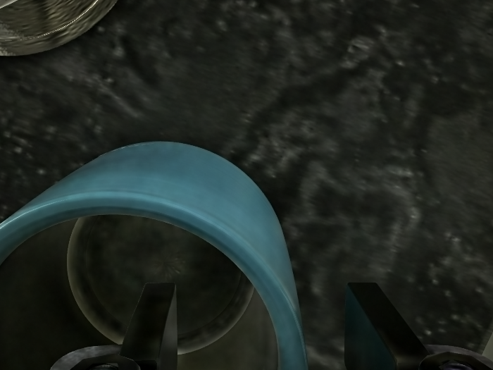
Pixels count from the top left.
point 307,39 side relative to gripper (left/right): Right
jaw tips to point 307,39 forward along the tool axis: 0.069 meters
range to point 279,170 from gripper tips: 0.073 meters
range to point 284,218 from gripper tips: 0.070 meters
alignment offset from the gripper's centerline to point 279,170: Right by 0.011 meters, up by 0.024 meters
